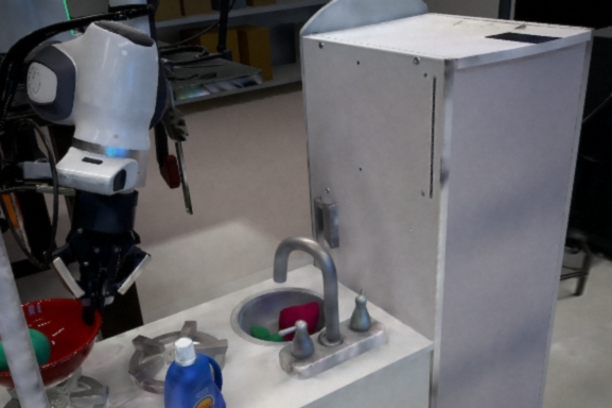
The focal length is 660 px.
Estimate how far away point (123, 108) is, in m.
0.717
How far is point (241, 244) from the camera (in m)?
2.207
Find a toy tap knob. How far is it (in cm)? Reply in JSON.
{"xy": [299, 341], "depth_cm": 85.3}
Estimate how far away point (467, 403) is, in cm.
100.5
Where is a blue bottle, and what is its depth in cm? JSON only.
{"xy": [187, 391], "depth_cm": 72.5}
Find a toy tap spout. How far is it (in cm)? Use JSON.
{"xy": [280, 255], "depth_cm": 87.5}
